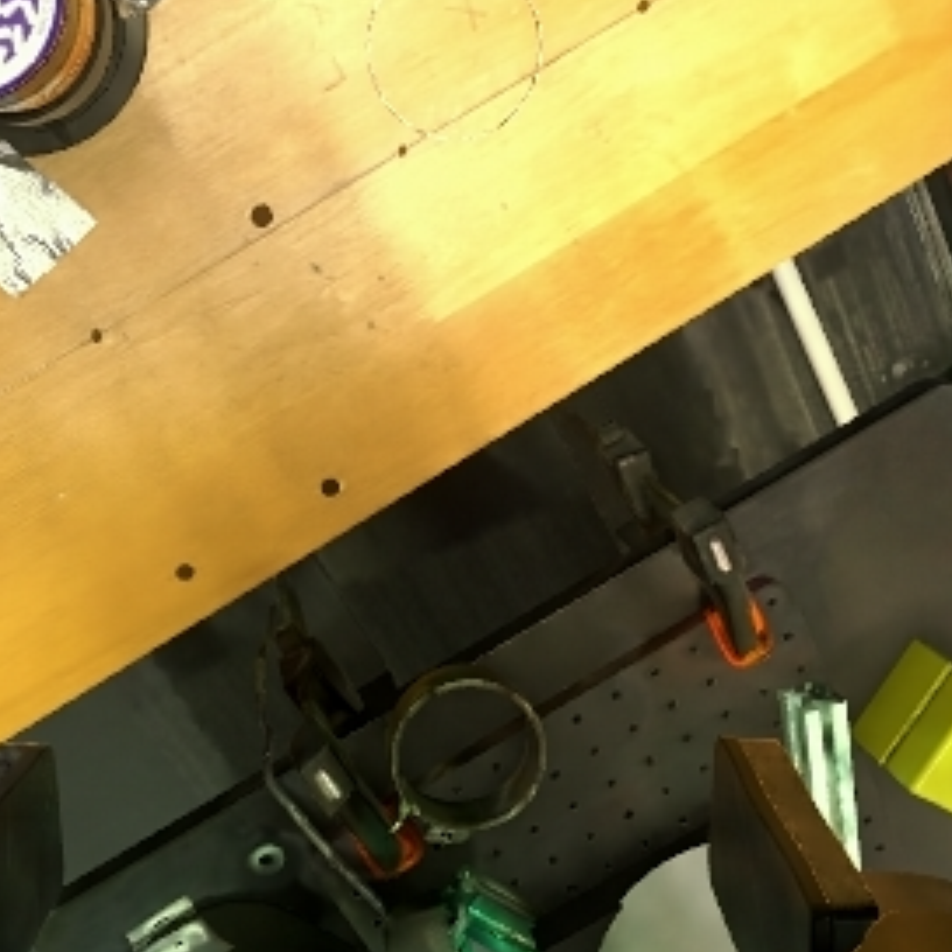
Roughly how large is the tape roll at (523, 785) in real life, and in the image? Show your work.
True size ~ 8.7 cm
Opposite edges: (465, 665), (465, 829)
Size in the image = 829 - 665 = 164 px
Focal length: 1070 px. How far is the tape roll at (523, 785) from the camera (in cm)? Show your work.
Depth = focal length * true size / size in the image = 1070 * 8.7 / 164 = 56.8 cm
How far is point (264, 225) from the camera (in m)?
0.475
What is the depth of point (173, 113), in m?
0.453
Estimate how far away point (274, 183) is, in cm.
47.1
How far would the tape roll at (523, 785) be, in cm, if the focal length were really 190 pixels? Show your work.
Depth = focal length * true size / size in the image = 190 * 8.7 / 164 = 10.1 cm
